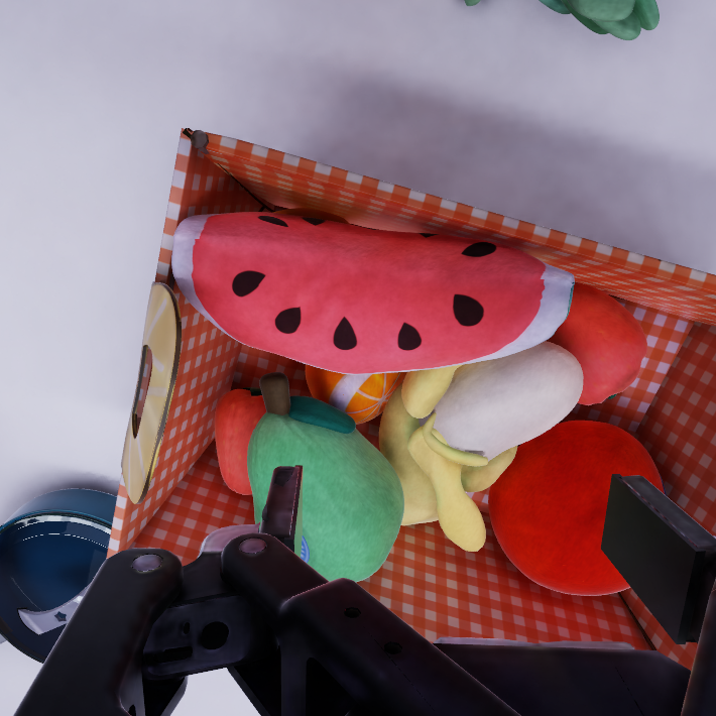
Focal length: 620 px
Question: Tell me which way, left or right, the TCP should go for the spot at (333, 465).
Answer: left

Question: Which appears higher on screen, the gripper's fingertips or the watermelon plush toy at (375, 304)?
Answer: the watermelon plush toy at (375, 304)

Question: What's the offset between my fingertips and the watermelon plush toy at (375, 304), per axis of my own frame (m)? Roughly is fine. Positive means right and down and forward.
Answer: -0.02, -0.04, 0.06

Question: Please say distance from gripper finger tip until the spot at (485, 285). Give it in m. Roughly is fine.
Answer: 0.07

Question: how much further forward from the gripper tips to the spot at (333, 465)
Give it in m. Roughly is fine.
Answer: 0.07

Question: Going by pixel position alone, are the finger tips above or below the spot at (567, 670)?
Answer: above

